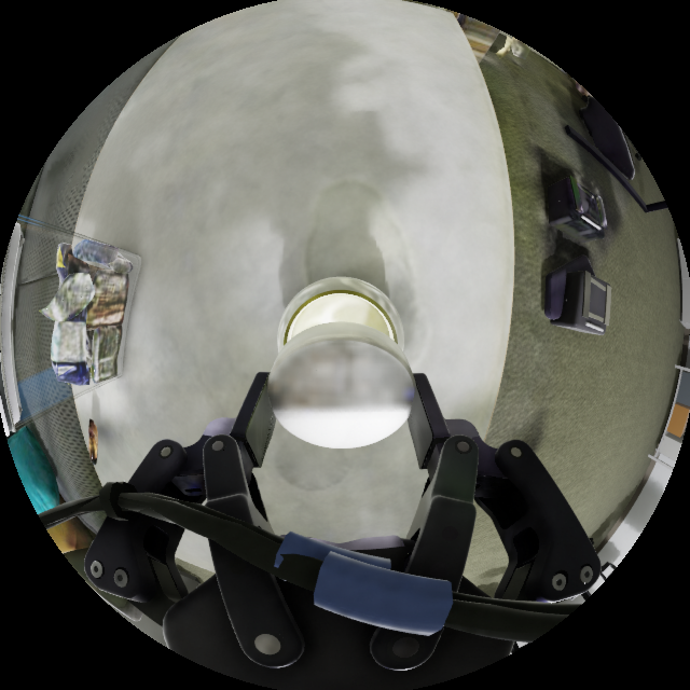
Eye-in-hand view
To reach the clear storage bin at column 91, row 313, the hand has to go left.
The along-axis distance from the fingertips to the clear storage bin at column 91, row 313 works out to 30 mm.
